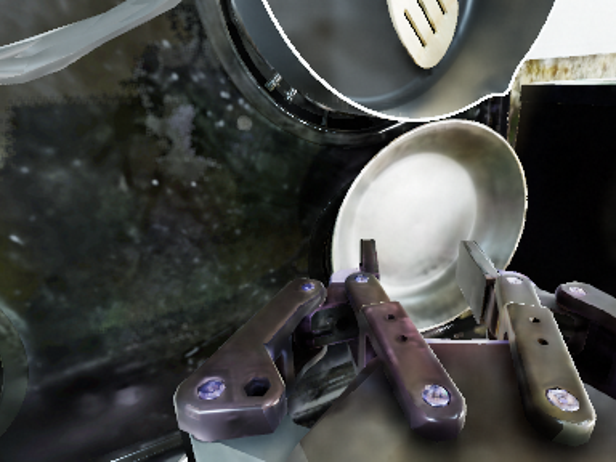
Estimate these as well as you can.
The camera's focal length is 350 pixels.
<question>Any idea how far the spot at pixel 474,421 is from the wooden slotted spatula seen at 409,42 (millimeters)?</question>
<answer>About 267 mm.</answer>
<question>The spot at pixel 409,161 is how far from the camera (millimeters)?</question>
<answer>About 319 mm.</answer>
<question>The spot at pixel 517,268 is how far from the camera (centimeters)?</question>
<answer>About 43.9 cm.</answer>
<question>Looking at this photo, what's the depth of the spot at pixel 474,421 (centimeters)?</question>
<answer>About 6.9 cm.</answer>
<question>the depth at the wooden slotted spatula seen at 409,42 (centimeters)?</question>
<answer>About 25.9 cm.</answer>
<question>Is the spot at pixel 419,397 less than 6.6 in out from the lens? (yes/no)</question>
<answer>Yes.</answer>
